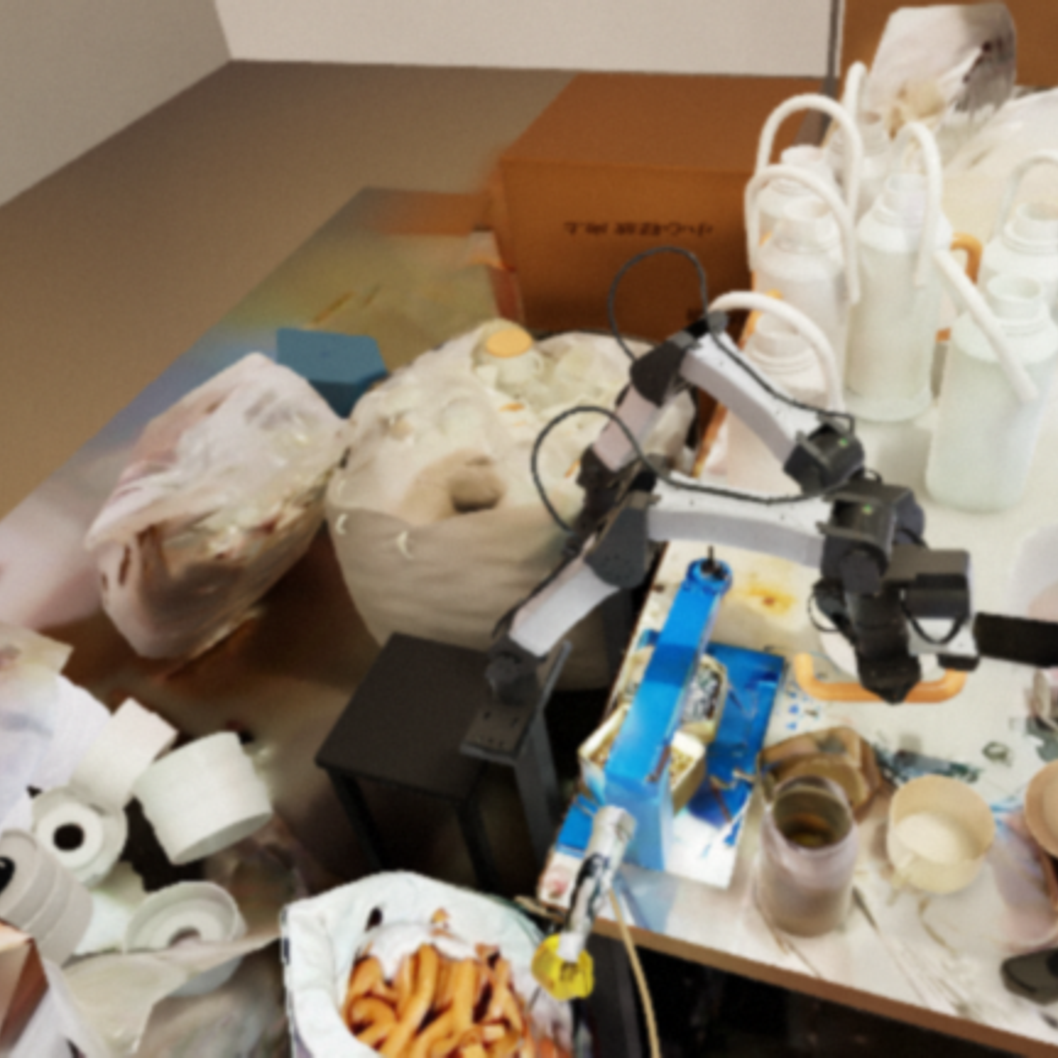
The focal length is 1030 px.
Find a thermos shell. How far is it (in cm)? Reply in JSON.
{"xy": [1000, 439], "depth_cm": 147.5}
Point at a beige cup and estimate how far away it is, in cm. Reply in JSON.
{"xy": [926, 851], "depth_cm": 117.8}
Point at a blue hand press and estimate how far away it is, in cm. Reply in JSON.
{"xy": [740, 735], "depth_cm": 131.0}
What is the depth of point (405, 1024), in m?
1.303
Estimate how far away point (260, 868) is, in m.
1.634
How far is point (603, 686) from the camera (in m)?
2.214
